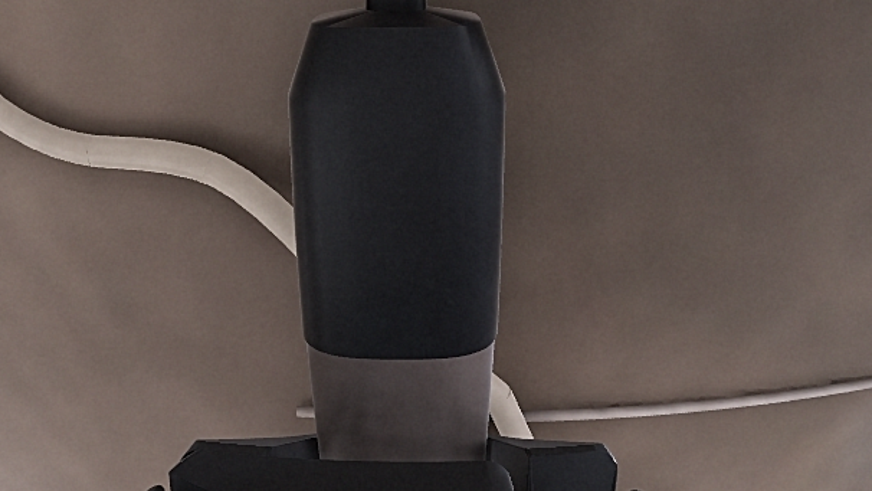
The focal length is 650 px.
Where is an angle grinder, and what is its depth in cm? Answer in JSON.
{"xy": [397, 350], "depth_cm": 14.4}
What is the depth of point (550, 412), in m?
0.206
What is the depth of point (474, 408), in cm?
15.5
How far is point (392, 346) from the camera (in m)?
0.144
